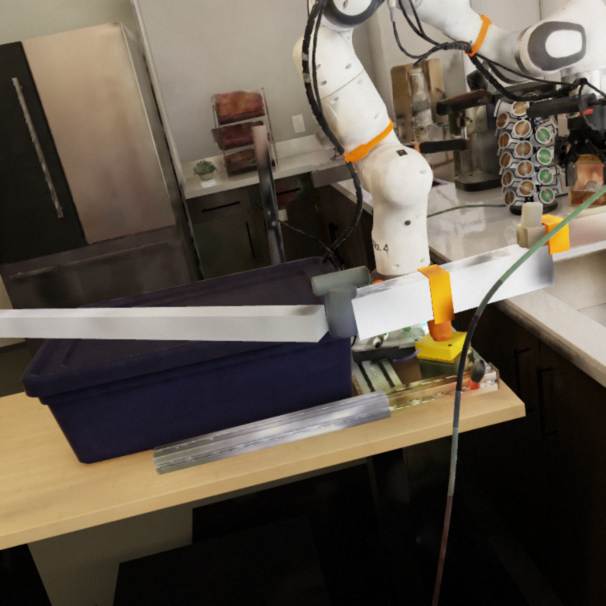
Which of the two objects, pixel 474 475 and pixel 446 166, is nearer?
pixel 474 475

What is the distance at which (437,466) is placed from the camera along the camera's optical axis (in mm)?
2297

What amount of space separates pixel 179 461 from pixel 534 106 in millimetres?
941

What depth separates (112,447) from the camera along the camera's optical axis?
1.180m

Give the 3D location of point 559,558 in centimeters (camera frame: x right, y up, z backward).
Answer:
(59.7, -59.5, -150.5)

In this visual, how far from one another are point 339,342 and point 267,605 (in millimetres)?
681

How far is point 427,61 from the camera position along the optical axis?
2763 millimetres

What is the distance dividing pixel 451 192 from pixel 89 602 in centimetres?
187.2

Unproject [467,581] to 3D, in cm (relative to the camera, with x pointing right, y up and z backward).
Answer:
(45.7, -77.2, -179.3)

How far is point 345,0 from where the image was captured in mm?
1050

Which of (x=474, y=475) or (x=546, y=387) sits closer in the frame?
(x=546, y=387)

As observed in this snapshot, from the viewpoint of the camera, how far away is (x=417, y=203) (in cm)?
118.2

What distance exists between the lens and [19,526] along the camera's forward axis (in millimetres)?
1044

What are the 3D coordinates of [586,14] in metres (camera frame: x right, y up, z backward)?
(0.517, 0.526, -1.177)

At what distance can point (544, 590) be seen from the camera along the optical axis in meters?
1.721

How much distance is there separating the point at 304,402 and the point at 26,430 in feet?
2.036

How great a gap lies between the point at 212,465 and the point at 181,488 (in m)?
0.069

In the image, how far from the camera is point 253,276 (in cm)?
146.7

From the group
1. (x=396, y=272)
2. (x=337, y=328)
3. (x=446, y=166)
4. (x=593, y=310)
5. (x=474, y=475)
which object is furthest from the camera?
(x=446, y=166)

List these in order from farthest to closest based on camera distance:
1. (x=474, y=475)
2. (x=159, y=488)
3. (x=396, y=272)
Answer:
(x=474, y=475)
(x=396, y=272)
(x=159, y=488)

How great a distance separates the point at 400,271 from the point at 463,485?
1183 millimetres

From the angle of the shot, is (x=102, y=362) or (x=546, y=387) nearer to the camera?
(x=102, y=362)

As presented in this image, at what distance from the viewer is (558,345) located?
119.8 cm
